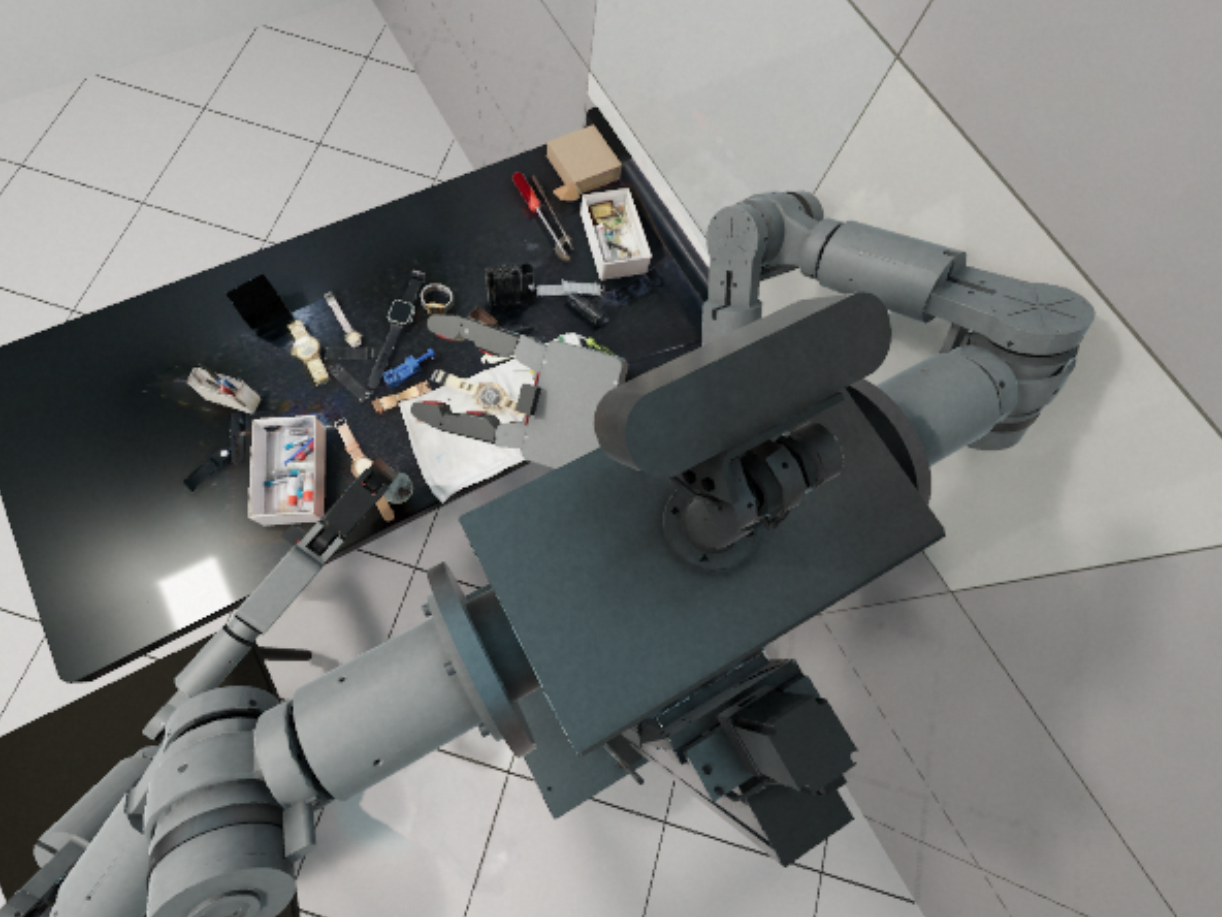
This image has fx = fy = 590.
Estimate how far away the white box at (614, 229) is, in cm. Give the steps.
Physical span ≈ 18.2 cm
Edges: (603, 192), (628, 276)
Span in pixels = √((628 - 603)² + (276 - 192)²) = 88 px
Distance = focal length × physical span / span in pixels = 590 × 18.2 / 88 = 122.0 cm
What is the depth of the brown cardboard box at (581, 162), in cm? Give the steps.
Physical span ≈ 12.8 cm
Edges: (570, 132), (591, 189)
Span in pixels = √((591 - 570)² + (189 - 132)²) = 61 px
Distance = focal length × physical span / span in pixels = 590 × 12.8 / 61 = 123.8 cm
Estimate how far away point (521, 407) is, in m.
0.83
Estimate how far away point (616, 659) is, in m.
0.40
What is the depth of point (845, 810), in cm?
54.4
